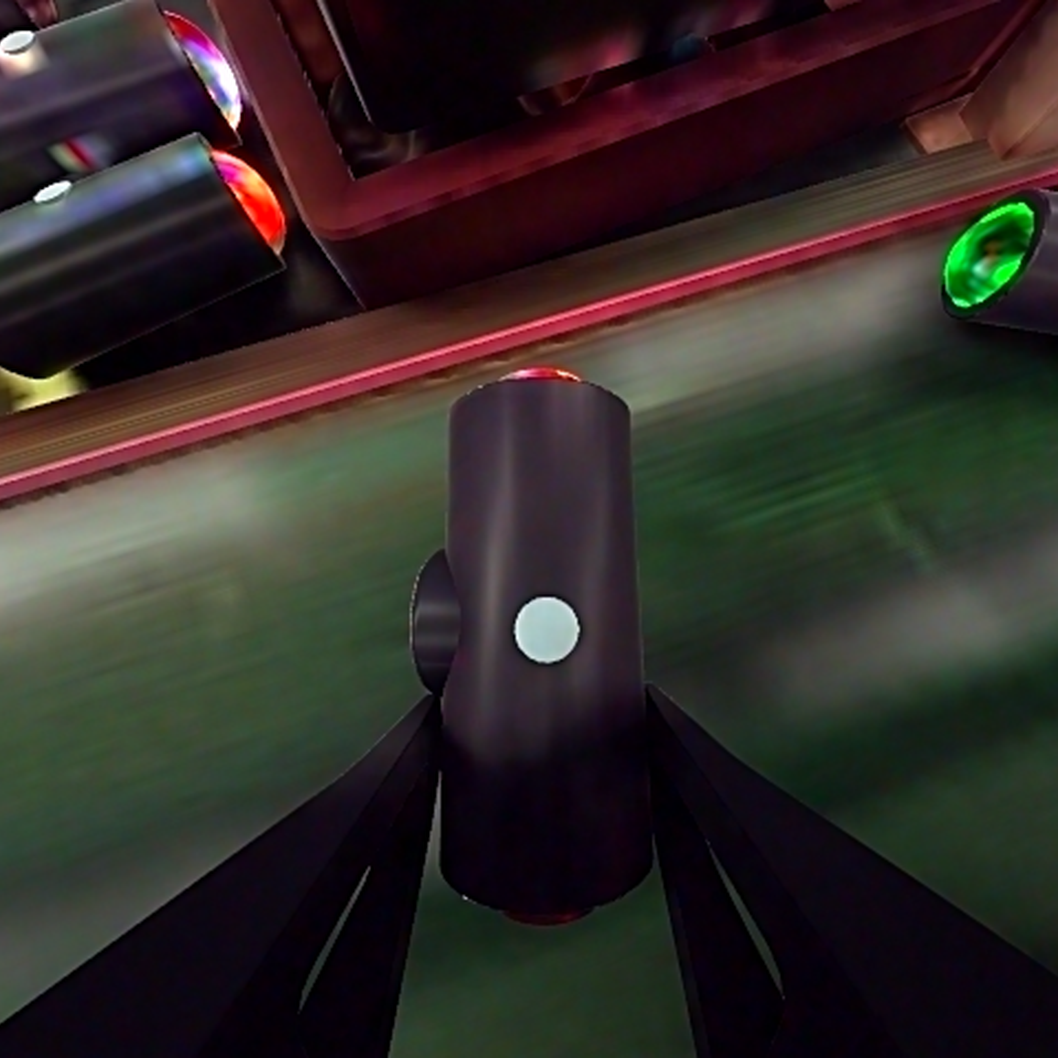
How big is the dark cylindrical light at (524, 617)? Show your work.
Real span ≈ 9.8 cm
Endpoints: (512, 373), (541, 925)
Apparent span = sqrt((541 - 512)^2 + (925 - 373)^2) = 553 px
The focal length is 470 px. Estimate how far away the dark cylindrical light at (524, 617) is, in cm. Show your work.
Distance = focal length * real span / apparent span = 470 * 9.8 / 553 = 8.3 cm
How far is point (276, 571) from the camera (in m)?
0.173
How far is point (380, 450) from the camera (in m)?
0.182
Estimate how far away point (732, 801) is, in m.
0.063
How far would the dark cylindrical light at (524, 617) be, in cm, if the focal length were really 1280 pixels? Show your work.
Distance = focal length * real span / apparent span = 1280 * 9.8 / 553 = 22.7 cm
